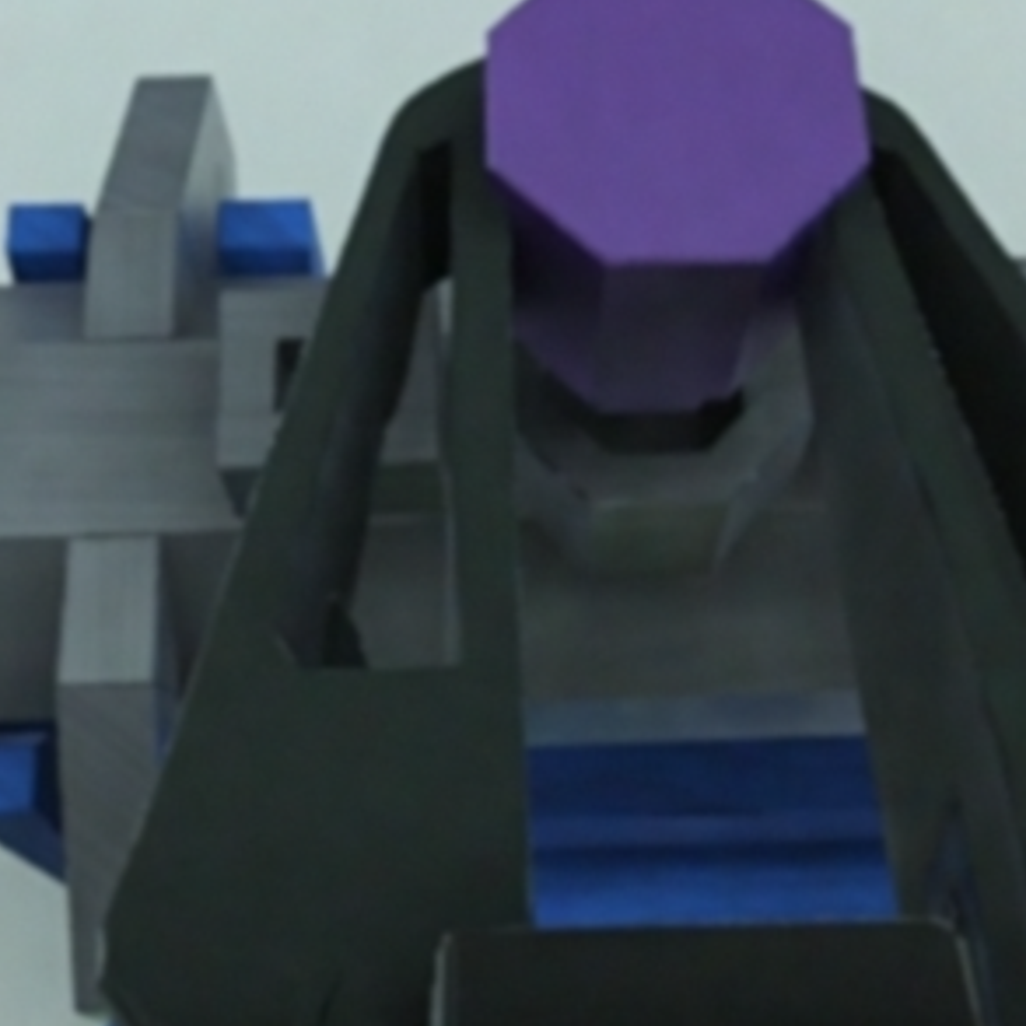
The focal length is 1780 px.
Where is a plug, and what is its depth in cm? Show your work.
Position in the image: (642, 64)
Endpoints: (487, 180), (864, 170)
Apparent span = √((864 − 487)² + (180 − 170)²) = 377 px
Real span ≈ 2.3 cm
Depth = focal length × real span / apparent span = 1780 × 2.3 / 377 = 10.9 cm
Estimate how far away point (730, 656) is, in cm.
15.6
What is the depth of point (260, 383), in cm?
14.3
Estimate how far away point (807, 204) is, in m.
0.105
